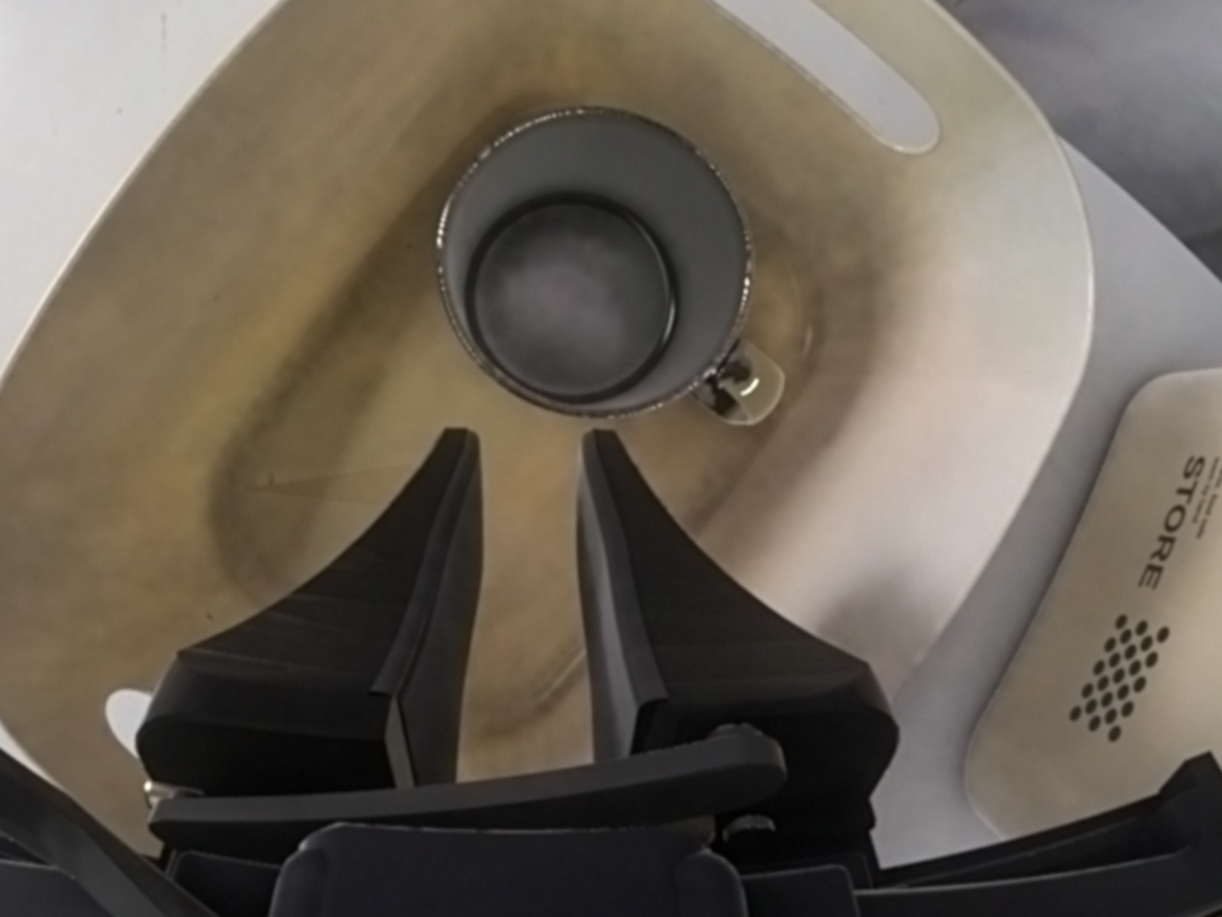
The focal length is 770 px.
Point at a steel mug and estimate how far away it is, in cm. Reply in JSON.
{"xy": [547, 272], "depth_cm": 27.1}
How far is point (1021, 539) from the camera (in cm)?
27.9
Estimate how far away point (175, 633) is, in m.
0.203
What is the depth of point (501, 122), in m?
0.272
